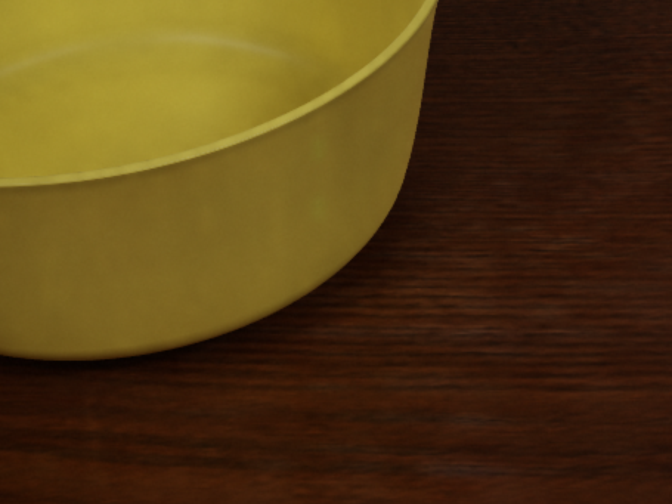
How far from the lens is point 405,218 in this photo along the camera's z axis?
0.38 meters

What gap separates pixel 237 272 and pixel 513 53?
0.10 meters

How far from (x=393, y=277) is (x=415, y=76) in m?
0.04

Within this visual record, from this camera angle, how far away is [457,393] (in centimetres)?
33.7

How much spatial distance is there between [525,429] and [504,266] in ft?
0.14

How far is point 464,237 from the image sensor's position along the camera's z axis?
369 millimetres

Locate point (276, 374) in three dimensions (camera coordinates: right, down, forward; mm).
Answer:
(-9, 20, 345)

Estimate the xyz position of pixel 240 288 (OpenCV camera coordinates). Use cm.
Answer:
(-1.5, 0.6, 33.6)

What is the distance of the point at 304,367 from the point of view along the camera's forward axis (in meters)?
0.35

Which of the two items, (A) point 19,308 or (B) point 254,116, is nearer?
(A) point 19,308

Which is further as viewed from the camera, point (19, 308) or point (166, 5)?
point (166, 5)

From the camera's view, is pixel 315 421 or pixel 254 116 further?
pixel 254 116

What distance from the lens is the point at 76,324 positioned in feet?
1.09

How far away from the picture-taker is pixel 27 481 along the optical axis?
331 mm

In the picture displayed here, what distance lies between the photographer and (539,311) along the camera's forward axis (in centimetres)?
35.1

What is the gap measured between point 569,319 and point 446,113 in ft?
0.22

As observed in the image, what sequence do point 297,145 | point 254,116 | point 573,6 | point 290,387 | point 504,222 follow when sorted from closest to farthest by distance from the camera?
1. point 297,145
2. point 290,387
3. point 504,222
4. point 254,116
5. point 573,6

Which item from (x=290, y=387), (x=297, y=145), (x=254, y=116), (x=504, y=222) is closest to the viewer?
(x=297, y=145)

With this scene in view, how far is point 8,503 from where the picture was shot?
1.073ft

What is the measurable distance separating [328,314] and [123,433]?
0.135 feet

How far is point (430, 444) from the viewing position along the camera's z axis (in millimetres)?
328

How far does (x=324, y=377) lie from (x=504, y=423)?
3.1 cm

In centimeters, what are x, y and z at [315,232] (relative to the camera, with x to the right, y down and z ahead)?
(-0.3, -0.3, 33.8)
